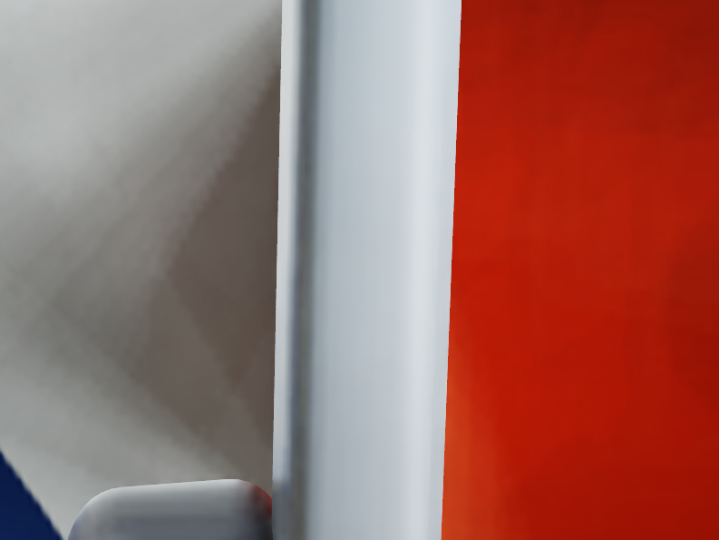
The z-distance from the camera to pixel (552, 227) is 21.0 cm.
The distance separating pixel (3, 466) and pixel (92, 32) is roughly 6.8 cm.
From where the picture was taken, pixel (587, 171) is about 20.9 cm away.
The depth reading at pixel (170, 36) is 20.7 cm.
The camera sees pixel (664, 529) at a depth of 21.8 cm.
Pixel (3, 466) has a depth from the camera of 21.2 cm.
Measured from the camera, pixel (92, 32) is 20.5 cm away.
